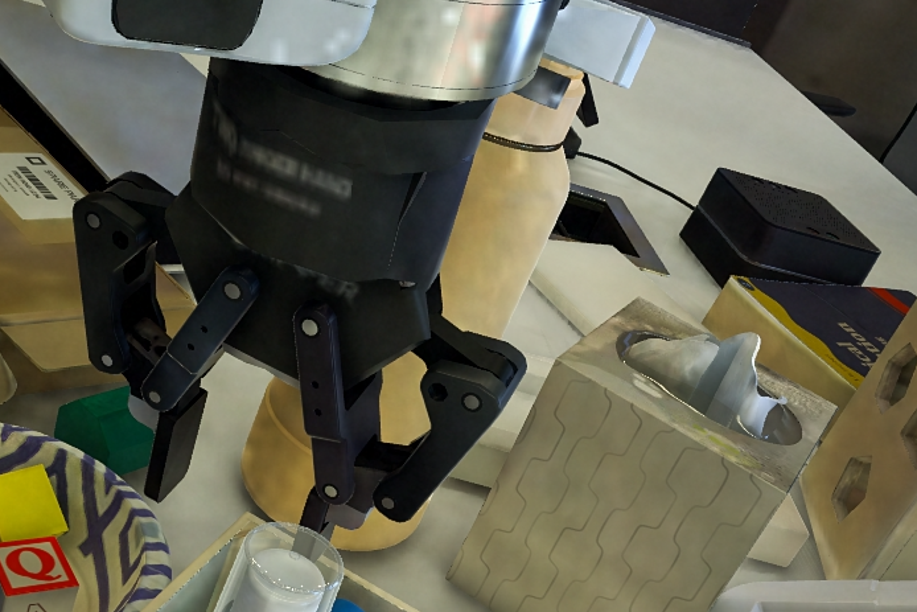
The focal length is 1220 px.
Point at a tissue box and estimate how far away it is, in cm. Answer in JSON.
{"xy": [593, 528], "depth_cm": 52.8}
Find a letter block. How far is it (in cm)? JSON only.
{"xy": [38, 574], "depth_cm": 45.2}
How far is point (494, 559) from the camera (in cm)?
56.1
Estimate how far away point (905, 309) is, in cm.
98.9
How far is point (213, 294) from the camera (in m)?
0.35
